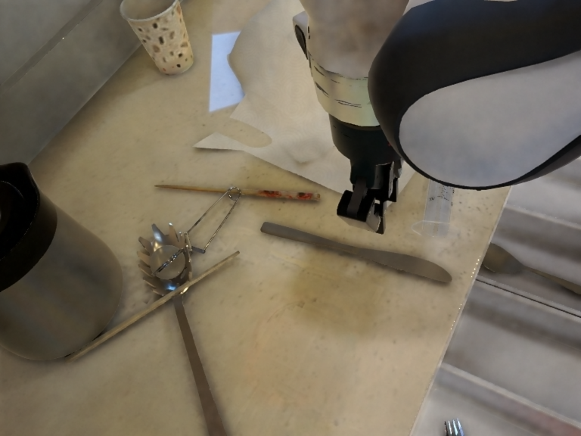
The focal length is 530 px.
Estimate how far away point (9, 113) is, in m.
0.726
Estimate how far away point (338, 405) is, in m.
0.511
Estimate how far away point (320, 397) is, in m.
0.518
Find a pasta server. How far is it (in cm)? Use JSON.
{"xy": [217, 428], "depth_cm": 50.7}
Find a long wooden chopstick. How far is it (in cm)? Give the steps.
Pixel: (173, 293)
Opposite edges: (65, 362), (239, 252)
Size in pixels = √((239 - 65)² + (362 - 252)²) = 206 px
True size ≈ 22.6 cm
Distance from the camera = focal length · true size / size in pixels = 530 · 22.6 / 206 = 58.1 cm
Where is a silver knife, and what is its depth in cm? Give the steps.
Pixel: (426, 269)
Opposite edges: (263, 223), (450, 275)
Size in pixels = √((450 - 263)² + (275 - 223)²) = 194 px
True size ≈ 22.3 cm
Distance from the camera = focal length · true size / size in pixels = 530 · 22.3 / 194 = 60.9 cm
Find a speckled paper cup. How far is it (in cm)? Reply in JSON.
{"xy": [173, 59], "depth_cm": 80.5}
